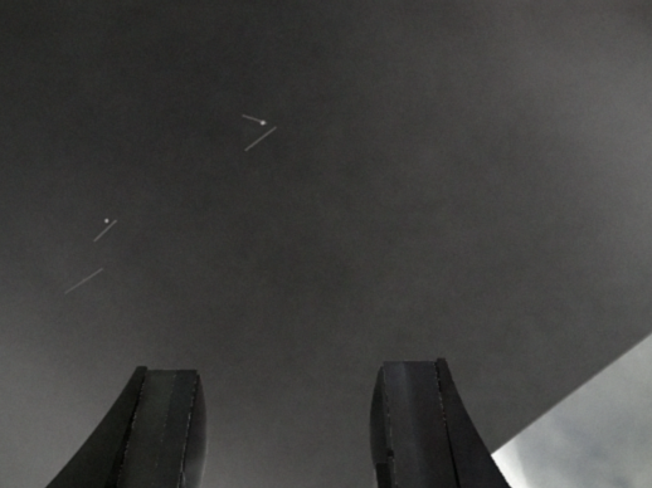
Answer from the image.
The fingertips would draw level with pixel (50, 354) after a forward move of 4 inches.
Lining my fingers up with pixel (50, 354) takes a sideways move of 4 inches to the left.
